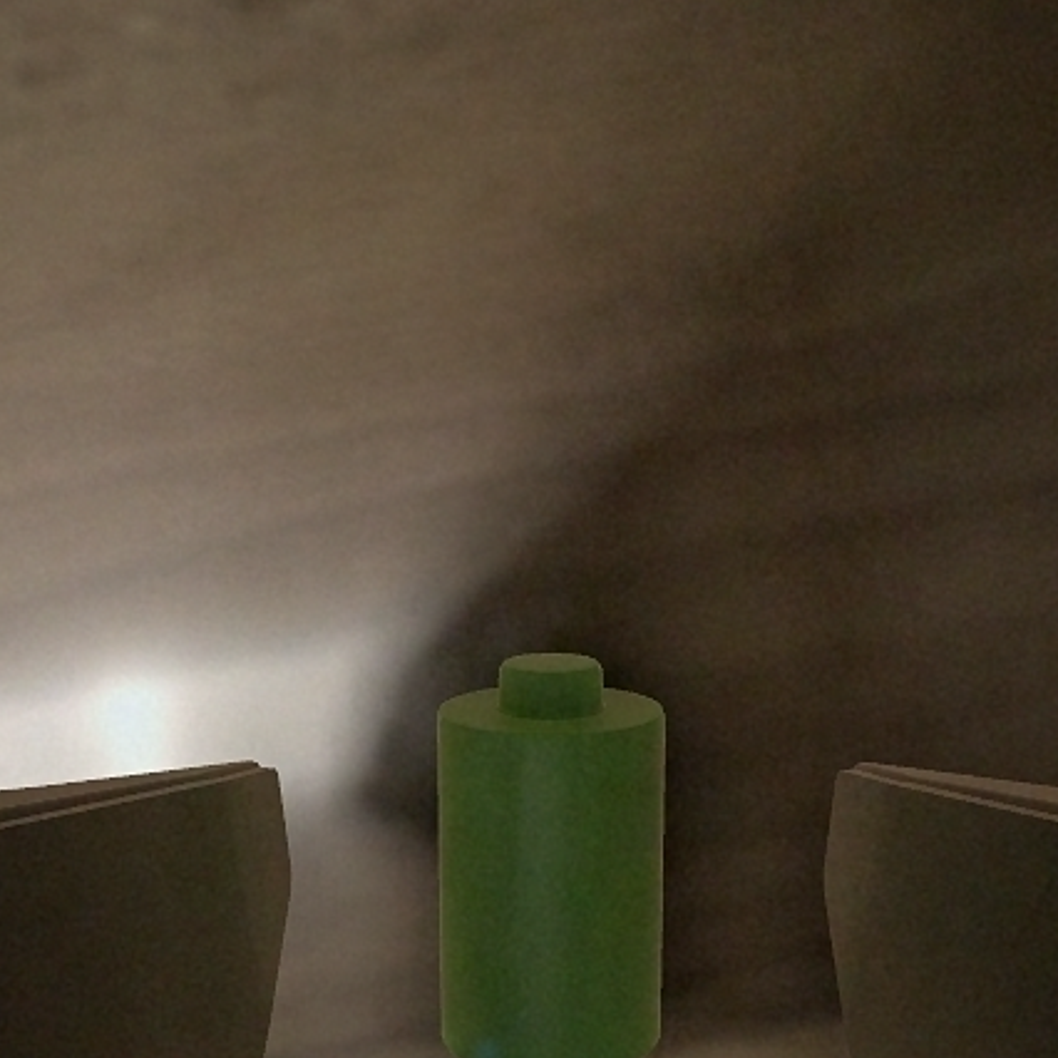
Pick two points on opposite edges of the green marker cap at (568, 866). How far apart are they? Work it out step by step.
Physical span ~ 1.6 cm
Edges: (439, 866), (662, 866)
Apparent span = 662 - 439 = 223 px
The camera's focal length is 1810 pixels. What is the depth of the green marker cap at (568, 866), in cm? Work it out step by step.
Depth = focal length * physical span / apparent span = 1810 * 1.6 / 223 = 13.0 cm
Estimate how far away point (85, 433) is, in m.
0.135
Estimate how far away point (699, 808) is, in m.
0.140
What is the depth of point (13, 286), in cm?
13.4
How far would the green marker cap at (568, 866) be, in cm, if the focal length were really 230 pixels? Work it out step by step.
Depth = focal length * physical span / apparent span = 230 * 1.6 / 223 = 1.7 cm
